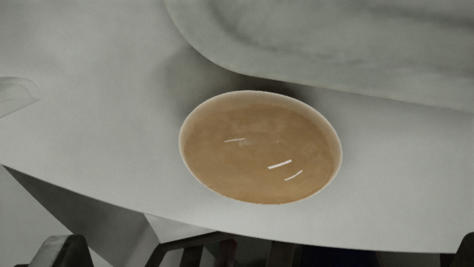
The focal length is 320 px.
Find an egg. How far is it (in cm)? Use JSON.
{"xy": [280, 146], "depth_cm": 10.6}
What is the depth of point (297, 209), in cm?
17.2
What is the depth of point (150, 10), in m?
0.130
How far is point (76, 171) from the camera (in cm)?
18.7
